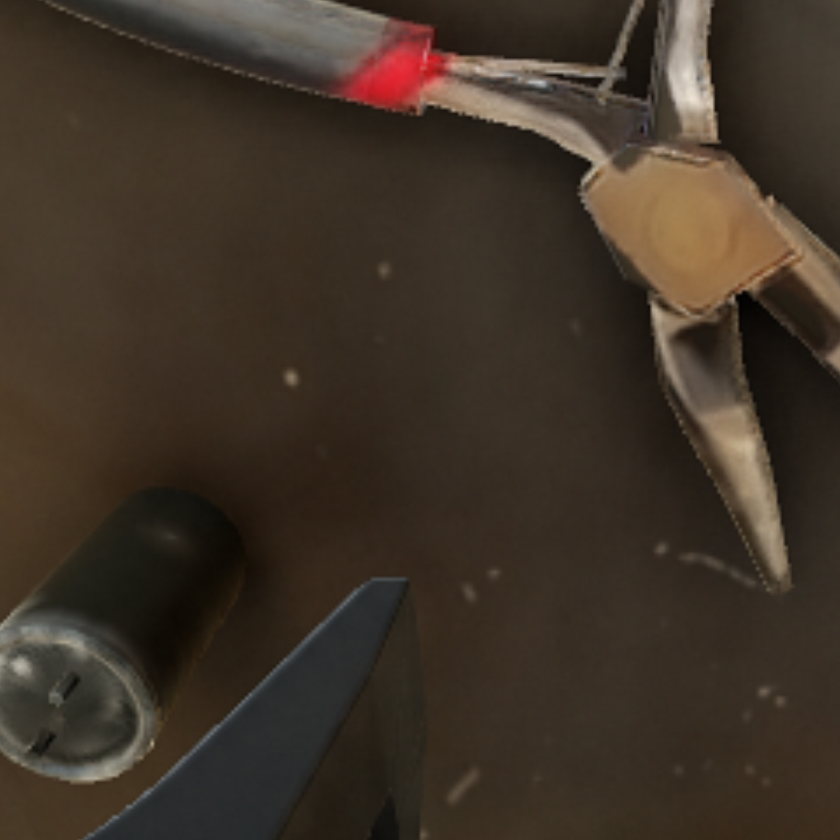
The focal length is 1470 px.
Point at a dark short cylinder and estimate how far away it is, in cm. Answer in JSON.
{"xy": [75, 712], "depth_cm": 12.0}
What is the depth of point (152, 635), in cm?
12.3
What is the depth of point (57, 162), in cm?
13.3
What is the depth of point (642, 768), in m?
0.16
